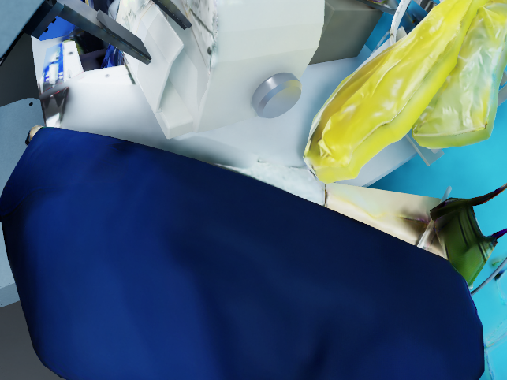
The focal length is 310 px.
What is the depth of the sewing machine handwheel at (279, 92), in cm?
28.1
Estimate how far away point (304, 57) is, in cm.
27.7
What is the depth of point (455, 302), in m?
0.23
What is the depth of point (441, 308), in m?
0.22
